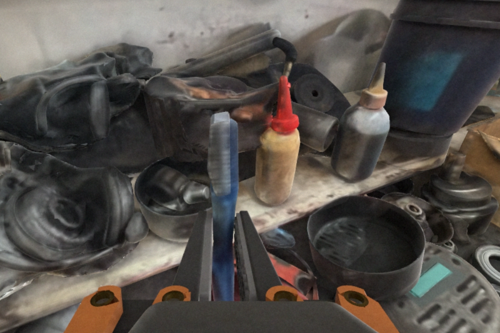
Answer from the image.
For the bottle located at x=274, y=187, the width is four centimetres.
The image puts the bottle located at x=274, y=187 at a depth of twenty-six centimetres.
